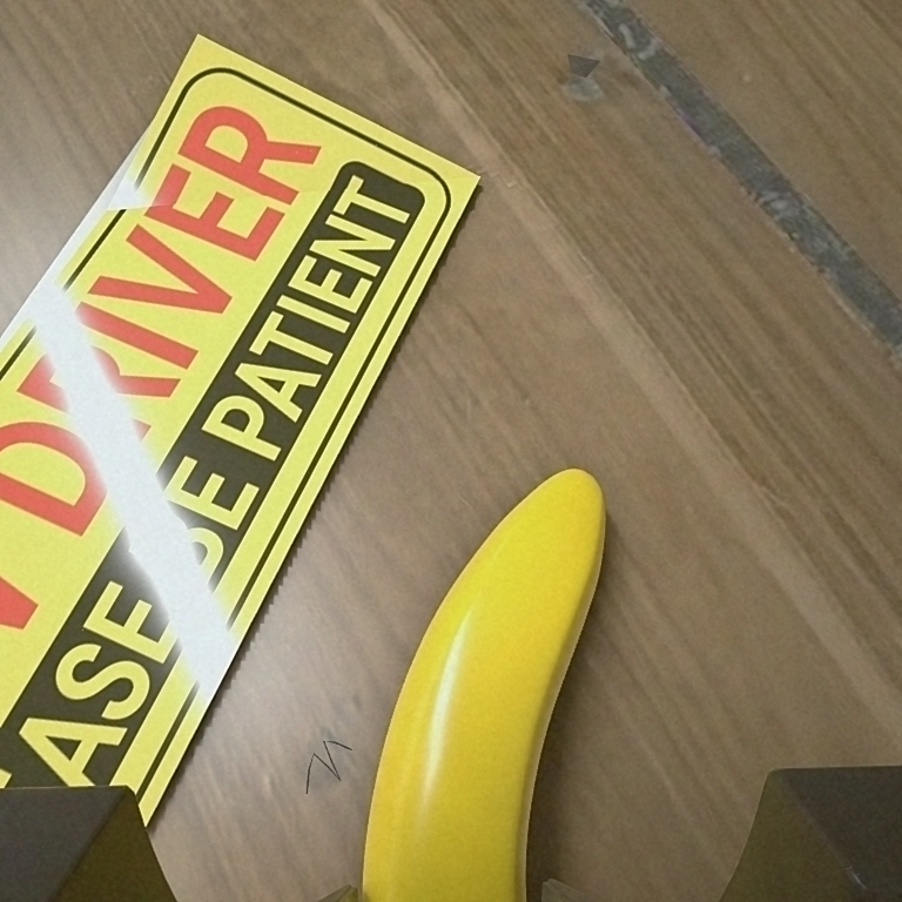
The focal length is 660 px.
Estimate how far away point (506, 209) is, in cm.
22.0
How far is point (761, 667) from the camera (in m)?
0.177
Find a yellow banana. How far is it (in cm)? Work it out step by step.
Location: (457, 775)
Endpoints: (408, 671), (554, 704)
Span in pixels = √((554 − 408)² + (704 − 671)²) = 150 px
Real span ≈ 3.3 cm
Depth = focal length × real span ÷ span in pixels = 660 × 3.3 ÷ 150 = 14.5 cm
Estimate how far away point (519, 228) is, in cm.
21.8
